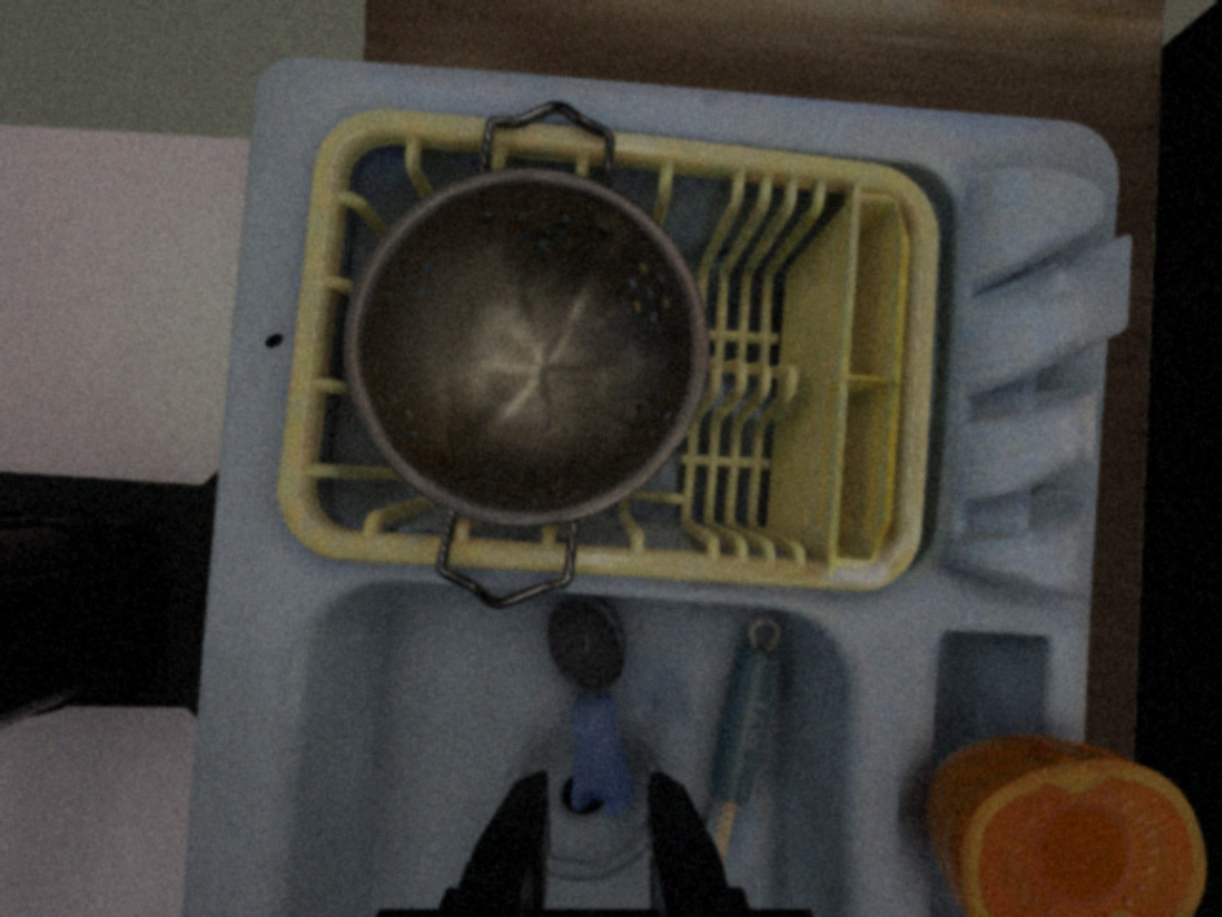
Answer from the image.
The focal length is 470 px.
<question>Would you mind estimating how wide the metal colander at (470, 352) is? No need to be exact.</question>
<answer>0.10 m</answer>
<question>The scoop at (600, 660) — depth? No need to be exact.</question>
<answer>0.19 m</answer>
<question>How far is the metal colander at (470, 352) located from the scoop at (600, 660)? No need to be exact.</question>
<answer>0.13 m</answer>
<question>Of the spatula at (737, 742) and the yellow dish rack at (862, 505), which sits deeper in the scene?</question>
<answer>The spatula</answer>
